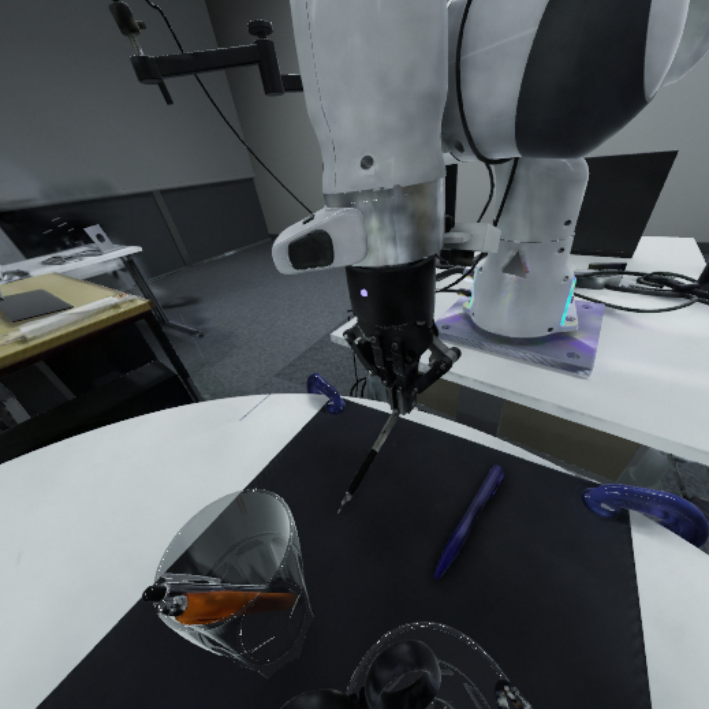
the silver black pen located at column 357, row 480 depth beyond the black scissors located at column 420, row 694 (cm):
17.9
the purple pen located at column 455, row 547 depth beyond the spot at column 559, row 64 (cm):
10.9
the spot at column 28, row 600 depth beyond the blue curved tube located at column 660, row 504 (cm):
6.2
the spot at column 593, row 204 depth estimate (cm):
66.6
